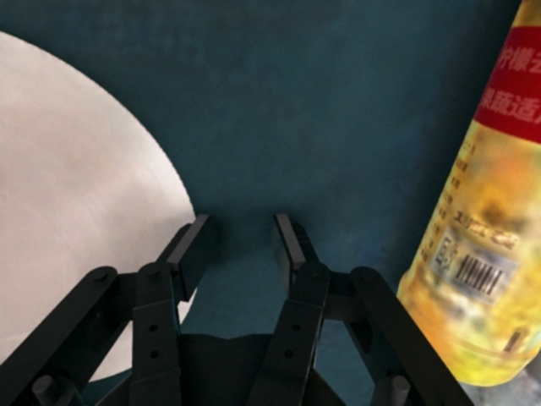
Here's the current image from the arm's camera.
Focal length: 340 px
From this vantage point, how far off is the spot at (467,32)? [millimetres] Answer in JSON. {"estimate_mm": 135}
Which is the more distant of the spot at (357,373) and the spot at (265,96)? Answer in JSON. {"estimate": "spot at (357,373)"}
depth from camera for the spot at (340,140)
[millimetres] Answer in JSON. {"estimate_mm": 155}
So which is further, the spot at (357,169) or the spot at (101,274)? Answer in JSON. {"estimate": "spot at (357,169)"}
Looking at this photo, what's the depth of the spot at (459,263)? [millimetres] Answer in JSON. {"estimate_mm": 131}
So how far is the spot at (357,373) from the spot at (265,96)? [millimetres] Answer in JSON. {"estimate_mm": 187}
